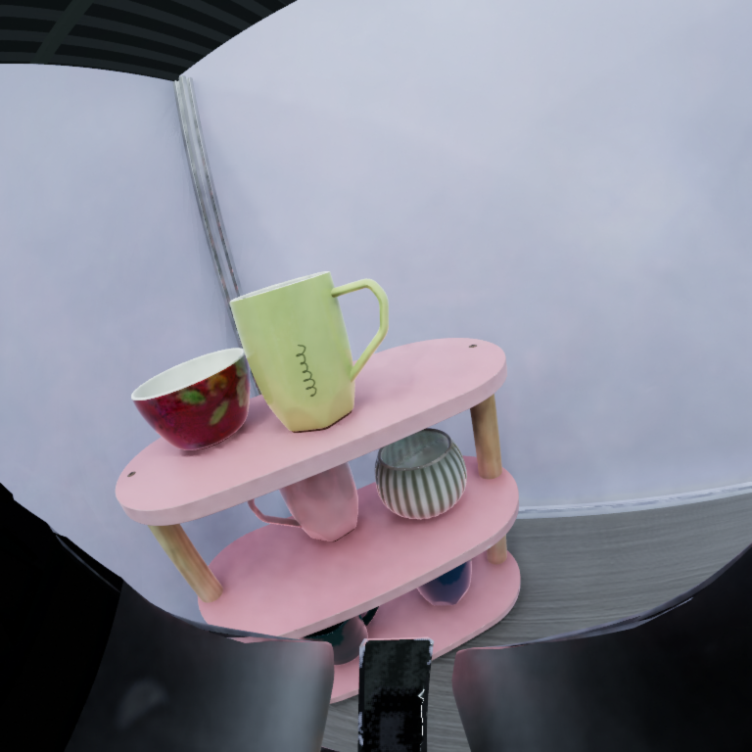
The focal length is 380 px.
To line the gripper up with the bowl at (170, 399), it should move 161 mm left and 33 mm up.
The gripper's remaining advance to be level with the bowl at (170, 399) is 199 mm.
Counting only the direction the gripper points, the light green mug at (272, 330) is ahead of the jaw tips by 187 mm.
Projected onto the approach axis, the distance from the fingertips to pixel (300, 588) comes to 273 mm.
